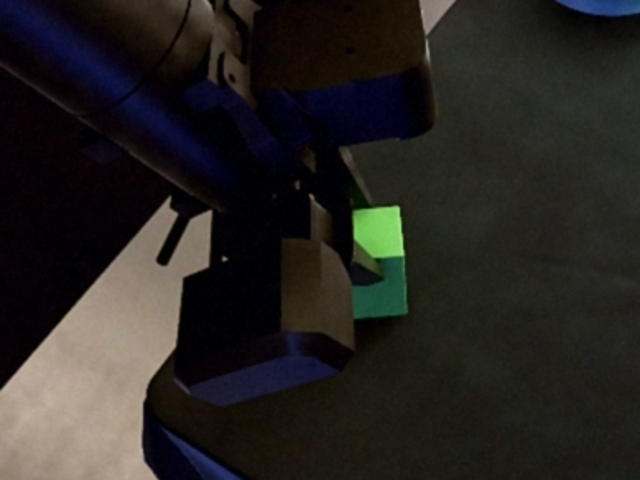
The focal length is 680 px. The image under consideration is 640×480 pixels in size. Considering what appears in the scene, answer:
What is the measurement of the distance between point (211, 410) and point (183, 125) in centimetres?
18.8

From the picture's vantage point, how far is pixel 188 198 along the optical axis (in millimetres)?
255

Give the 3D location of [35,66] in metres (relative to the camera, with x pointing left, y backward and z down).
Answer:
(0.079, -0.195, -0.049)

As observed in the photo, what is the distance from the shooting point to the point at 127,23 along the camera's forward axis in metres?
0.19

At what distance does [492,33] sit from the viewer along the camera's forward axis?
0.48 meters

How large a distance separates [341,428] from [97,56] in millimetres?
222

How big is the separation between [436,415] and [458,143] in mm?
177

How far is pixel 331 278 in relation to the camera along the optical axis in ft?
0.73

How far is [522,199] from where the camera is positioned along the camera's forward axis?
0.40 metres

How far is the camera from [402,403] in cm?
34.5

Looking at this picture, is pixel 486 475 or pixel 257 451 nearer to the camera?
pixel 486 475

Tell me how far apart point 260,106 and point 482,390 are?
201mm

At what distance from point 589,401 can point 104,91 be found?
0.879 ft

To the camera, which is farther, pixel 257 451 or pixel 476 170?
pixel 476 170

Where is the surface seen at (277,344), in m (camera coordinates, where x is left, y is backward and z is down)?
(0.013, -0.206, 0.031)

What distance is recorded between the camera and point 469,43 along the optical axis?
18.69 inches

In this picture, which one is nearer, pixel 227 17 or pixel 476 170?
pixel 227 17

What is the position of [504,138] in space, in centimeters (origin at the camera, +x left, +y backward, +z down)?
(-11.8, -42.6, -6.5)

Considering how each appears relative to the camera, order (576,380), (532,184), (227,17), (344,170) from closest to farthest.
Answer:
1. (227,17)
2. (344,170)
3. (576,380)
4. (532,184)

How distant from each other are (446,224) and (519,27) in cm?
17.8

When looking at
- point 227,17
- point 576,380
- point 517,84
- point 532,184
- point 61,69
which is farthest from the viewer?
point 517,84

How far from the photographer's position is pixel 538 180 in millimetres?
406

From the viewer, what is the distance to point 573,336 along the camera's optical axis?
35.1 centimetres
